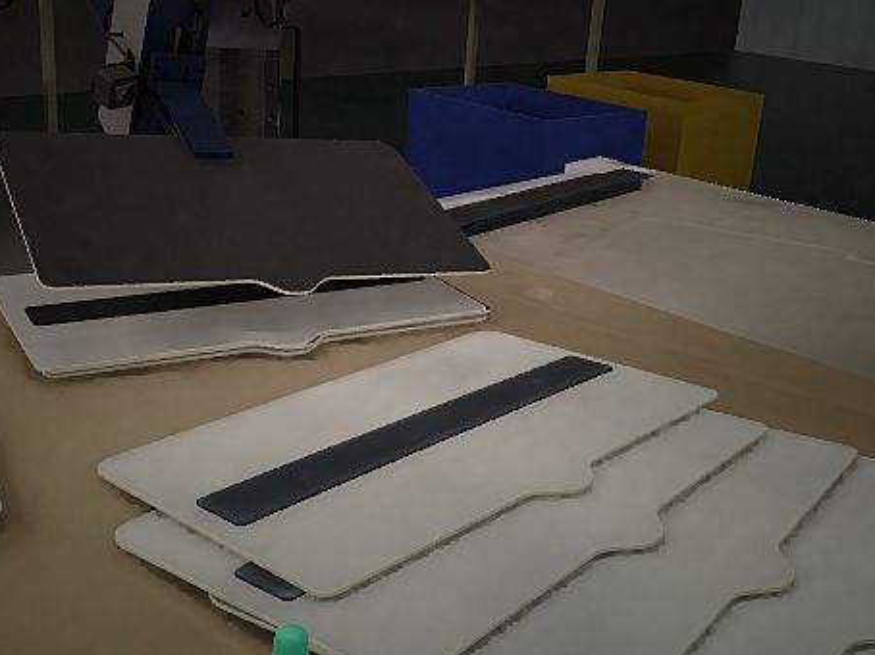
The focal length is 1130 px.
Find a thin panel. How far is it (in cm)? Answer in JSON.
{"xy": [101, 222], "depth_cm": 64.2}
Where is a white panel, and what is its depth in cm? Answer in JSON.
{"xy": [814, 609], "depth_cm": 40.7}
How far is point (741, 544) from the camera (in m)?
0.447
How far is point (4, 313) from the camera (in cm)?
66.6
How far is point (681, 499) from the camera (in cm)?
48.5
